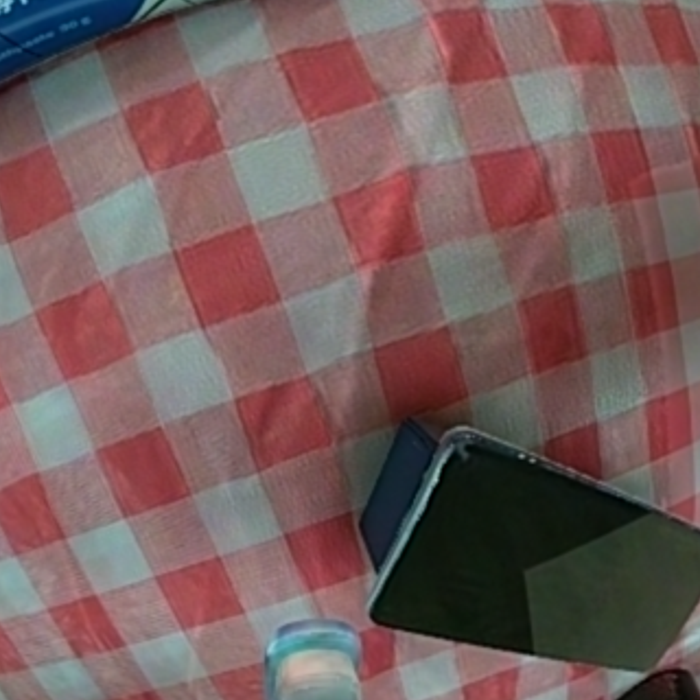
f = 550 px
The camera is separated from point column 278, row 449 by 8.3 inches.
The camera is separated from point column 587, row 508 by 7.1 inches.
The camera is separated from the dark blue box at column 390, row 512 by 7.6 inches.
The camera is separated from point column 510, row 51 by 8.1 inches.
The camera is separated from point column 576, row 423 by 9.1 inches.
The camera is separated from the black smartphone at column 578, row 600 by 7.3 inches.
